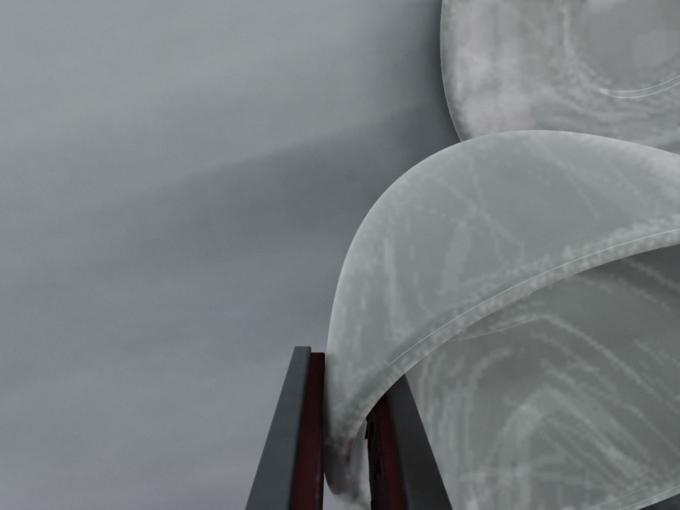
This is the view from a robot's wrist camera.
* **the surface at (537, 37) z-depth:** 13 cm
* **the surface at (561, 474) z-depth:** 11 cm
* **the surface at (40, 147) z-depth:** 14 cm
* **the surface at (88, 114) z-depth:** 13 cm
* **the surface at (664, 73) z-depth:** 14 cm
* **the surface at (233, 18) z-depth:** 12 cm
